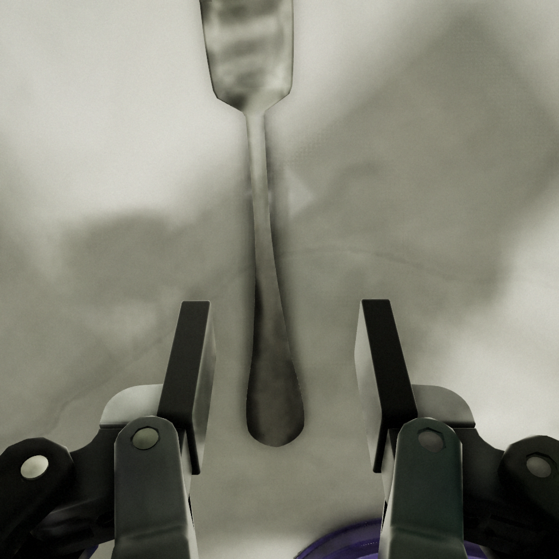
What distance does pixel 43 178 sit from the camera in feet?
0.589

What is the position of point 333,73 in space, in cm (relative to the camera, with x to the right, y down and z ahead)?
(1.6, -6.3, 16.7)

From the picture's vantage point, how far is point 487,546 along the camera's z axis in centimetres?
10.6

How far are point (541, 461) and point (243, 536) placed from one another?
0.169 meters

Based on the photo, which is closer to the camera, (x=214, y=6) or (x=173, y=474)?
(x=173, y=474)

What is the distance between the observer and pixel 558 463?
97mm

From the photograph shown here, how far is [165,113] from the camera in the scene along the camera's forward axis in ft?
0.563

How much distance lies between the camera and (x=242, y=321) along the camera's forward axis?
0.197 m

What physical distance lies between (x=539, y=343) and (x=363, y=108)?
106 millimetres

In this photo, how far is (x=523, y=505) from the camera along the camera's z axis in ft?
0.311

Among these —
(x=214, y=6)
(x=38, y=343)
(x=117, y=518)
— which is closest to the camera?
(x=117, y=518)

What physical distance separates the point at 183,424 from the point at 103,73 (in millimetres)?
113

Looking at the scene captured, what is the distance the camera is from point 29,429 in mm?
215

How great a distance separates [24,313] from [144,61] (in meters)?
0.098

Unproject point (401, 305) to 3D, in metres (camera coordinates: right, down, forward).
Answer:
(0.043, 0.009, 0.195)

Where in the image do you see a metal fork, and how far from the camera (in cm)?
(265, 78), 16.5 cm

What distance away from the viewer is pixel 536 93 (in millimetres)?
169

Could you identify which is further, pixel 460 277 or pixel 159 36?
pixel 460 277
